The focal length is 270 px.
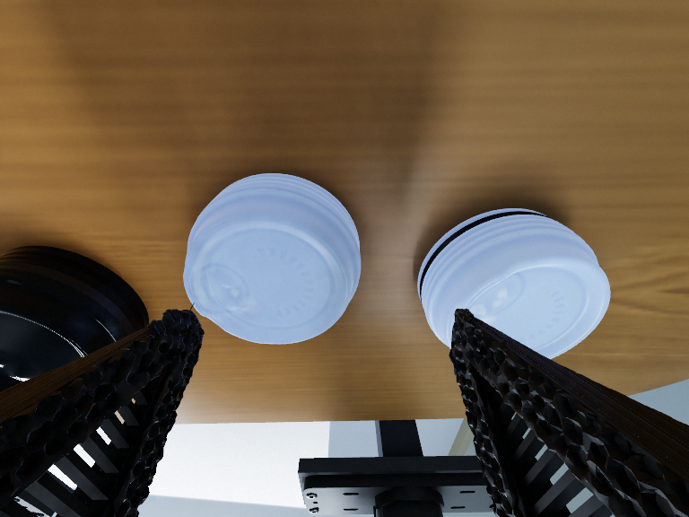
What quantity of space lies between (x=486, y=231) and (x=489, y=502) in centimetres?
30.7

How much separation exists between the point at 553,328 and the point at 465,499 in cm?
24.4

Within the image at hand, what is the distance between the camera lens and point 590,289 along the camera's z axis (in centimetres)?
11.8

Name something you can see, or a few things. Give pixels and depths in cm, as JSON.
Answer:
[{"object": "black lid", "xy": [12, 265], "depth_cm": 12.9}, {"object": "white lid", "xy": [472, 230], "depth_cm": 12.8}]

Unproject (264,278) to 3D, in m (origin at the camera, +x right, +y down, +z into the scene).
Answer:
(-0.035, 0.009, 0.120)

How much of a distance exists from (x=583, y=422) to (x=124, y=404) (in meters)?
0.10

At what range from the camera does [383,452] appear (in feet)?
0.93

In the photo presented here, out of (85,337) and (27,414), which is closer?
(27,414)

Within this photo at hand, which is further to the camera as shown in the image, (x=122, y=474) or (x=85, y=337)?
(x=85, y=337)

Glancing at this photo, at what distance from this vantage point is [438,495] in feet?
0.83

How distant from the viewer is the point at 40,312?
0.400 ft

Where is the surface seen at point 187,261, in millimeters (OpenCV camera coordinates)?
(-64, 1, 111)

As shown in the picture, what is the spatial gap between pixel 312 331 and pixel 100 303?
11.0 centimetres

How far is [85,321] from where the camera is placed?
0.13 metres

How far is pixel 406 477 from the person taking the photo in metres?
0.26

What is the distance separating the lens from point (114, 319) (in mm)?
143

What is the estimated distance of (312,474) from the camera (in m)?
0.26

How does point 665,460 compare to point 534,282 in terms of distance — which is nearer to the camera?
point 665,460
